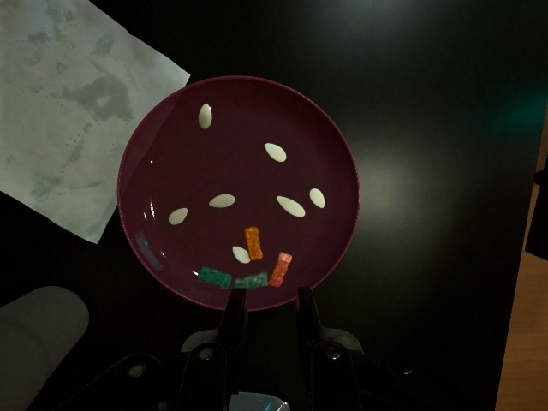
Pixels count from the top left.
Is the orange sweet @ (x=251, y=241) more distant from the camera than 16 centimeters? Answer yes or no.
Yes
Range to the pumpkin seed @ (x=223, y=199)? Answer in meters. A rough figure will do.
Roughly 0.22 meters.
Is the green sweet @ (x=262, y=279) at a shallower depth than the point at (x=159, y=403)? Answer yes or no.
No
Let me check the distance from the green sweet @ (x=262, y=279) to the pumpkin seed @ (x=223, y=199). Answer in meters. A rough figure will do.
Approximately 0.08 meters.
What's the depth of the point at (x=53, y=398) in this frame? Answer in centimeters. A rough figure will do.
Roughly 26 centimeters.
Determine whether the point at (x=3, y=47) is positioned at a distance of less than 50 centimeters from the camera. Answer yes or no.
Yes
